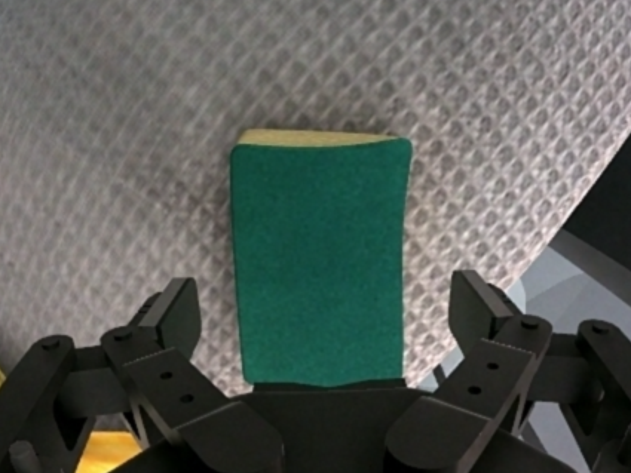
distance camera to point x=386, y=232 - 0.157 m.
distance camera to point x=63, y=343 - 0.099 m.
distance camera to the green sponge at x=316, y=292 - 0.162 m.
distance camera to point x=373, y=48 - 0.162 m.
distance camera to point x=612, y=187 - 0.328 m.
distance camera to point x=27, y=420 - 0.071 m.
